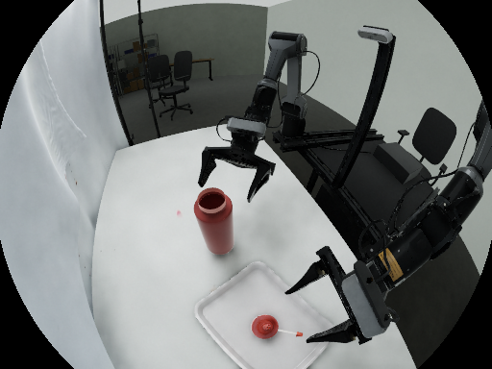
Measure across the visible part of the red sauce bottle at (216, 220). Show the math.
Physical span ≈ 6.3 cm
Endpoints: (198, 222), (233, 219)
Span in pixels = √((233 - 198)² + (222 - 219)²) = 35 px
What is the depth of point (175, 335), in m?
0.237
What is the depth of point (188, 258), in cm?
37.0
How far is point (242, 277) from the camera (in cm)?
33.9
